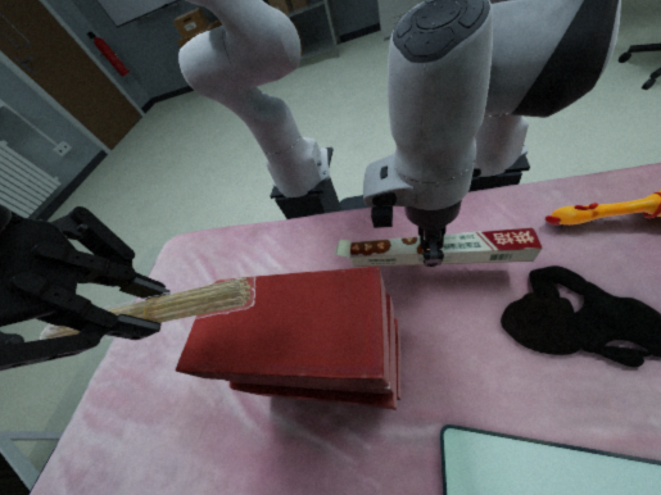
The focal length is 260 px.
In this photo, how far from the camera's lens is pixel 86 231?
230 mm

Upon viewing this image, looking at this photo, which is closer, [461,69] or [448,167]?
[461,69]

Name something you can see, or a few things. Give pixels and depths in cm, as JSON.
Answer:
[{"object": "red brick", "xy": [342, 325], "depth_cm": 26.9}, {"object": "black cloth", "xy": [624, 317], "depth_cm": 36.3}]

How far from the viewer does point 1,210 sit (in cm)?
17.0

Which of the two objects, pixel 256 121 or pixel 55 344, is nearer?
pixel 55 344

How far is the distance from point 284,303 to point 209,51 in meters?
0.506

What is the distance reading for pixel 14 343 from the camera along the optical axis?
166 mm

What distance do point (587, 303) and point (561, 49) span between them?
372 millimetres

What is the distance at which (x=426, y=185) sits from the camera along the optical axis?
0.912ft

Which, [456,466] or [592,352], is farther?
[592,352]

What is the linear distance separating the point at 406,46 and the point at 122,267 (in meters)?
0.305

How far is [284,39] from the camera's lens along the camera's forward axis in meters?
0.473

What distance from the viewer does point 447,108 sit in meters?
0.207

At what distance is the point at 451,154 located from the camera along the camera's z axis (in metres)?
0.247

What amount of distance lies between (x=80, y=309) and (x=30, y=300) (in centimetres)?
2.6

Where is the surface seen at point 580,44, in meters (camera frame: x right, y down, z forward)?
(0.202, -0.163, 0.202)

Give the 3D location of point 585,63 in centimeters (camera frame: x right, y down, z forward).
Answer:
(21.2, -15.2, 20.8)

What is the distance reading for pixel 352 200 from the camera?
4.850 ft
